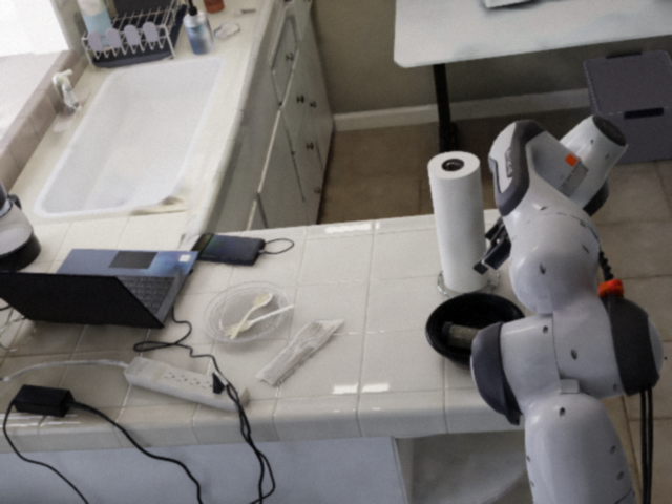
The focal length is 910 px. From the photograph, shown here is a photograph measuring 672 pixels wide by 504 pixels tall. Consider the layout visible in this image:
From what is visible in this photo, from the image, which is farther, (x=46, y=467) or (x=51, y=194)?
(x=51, y=194)

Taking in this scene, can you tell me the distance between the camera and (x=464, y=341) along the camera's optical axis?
65.69 inches

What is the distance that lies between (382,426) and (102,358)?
0.611 meters

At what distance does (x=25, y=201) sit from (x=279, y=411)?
1102 mm

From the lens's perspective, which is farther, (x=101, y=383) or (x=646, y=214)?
(x=646, y=214)

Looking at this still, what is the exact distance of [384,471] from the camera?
1.734 metres

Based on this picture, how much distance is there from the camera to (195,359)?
180.7 centimetres

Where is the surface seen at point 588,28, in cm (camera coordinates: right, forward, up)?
(82.4, 298.6, 72.8)

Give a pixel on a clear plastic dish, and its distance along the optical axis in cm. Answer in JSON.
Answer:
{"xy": [231, 311], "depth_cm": 189.4}

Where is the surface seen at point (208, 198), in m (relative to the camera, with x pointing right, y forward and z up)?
(-0.312, 2.234, 0.130)

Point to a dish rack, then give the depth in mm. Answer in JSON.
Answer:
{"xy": [162, 40], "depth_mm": 2982}

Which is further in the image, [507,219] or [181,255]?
[181,255]

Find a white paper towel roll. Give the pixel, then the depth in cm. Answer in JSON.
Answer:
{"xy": [459, 238], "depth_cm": 172.4}

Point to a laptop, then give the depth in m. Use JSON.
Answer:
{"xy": [57, 299], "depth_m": 1.838}

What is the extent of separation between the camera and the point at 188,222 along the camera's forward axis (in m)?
2.180

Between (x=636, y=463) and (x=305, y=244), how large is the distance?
1194 mm

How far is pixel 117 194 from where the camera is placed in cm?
258.4

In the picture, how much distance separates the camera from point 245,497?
183.3 cm

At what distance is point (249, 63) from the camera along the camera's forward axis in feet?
9.070

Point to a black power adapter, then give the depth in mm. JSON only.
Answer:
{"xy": [27, 402], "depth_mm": 1747}

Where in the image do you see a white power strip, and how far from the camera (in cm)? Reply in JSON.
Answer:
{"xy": [158, 372], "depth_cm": 175.2}

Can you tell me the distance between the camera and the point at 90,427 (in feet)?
5.613

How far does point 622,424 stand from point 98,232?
156.4 cm
